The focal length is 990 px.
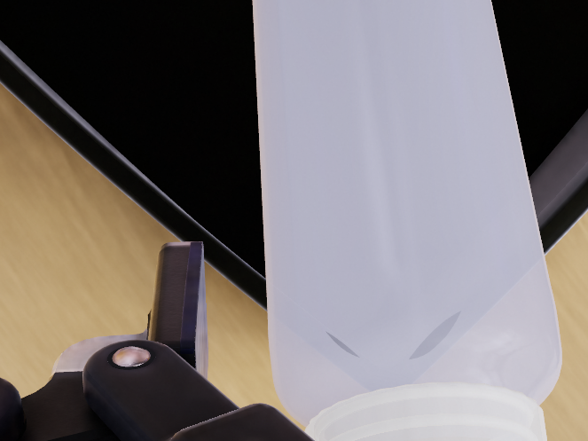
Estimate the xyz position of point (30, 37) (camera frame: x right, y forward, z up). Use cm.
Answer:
(-7.0, 26.0, 4.9)

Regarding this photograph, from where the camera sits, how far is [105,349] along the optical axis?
11.9 centimetres

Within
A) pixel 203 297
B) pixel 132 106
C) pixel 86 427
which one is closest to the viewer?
pixel 86 427

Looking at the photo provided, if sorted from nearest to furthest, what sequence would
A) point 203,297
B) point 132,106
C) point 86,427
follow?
point 86,427, point 203,297, point 132,106

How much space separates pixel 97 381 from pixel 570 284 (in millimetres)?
188

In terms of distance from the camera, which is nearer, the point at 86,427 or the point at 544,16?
the point at 86,427

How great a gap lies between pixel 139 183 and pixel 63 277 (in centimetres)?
7.5

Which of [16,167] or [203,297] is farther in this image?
[16,167]

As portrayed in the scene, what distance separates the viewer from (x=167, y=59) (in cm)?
26.3

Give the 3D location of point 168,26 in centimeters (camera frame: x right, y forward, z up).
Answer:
(-3.3, 26.3, 5.2)

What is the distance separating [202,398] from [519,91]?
0.605 feet

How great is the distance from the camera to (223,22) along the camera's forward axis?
264mm

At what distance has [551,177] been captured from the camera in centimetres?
24.2

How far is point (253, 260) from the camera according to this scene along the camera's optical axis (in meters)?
0.263

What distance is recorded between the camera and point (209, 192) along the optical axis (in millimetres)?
263

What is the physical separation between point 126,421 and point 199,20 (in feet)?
0.574

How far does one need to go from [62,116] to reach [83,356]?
0.081 meters

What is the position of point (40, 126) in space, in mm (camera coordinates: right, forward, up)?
(-69, 264, 25)

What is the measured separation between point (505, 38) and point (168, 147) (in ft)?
0.314

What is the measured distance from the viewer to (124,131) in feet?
0.858

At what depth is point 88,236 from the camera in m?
0.264

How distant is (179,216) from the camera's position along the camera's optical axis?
0.199m
